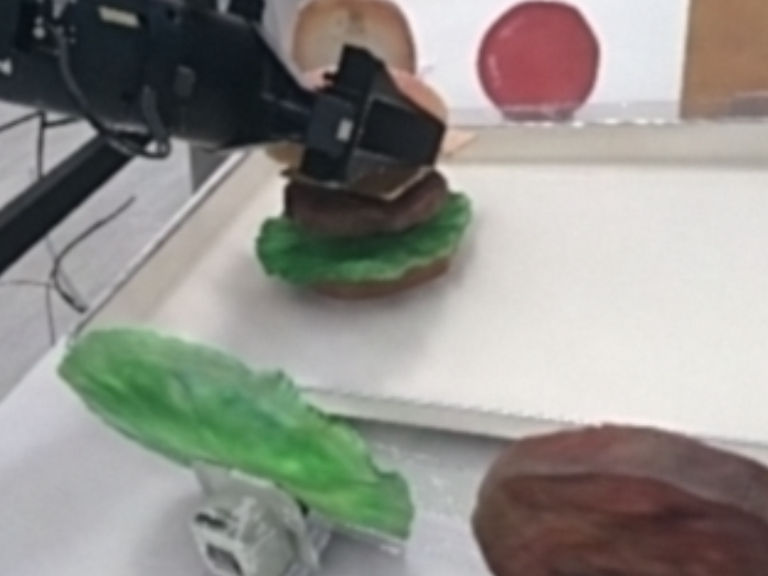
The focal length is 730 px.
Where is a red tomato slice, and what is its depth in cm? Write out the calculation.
Pixel: (547, 35)
Edge pixels: (478, 51), (600, 51)
Size in pixels = 600 − 478 = 122 px
True size ≈ 7.7 cm
Depth = focal length × true size / size in pixels = 730 × 7.7 / 122 = 46.1 cm
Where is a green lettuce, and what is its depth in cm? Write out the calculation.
Pixel: (272, 429)
Edge pixels: (62, 359), (405, 479)
Size in pixels = √((405 − 62)² + (479 − 359)²) = 363 px
True size ≈ 11.2 cm
Depth = focal length × true size / size in pixels = 730 × 11.2 / 363 = 22.5 cm
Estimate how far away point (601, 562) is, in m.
0.181
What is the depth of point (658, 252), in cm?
36.9
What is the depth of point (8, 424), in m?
0.352
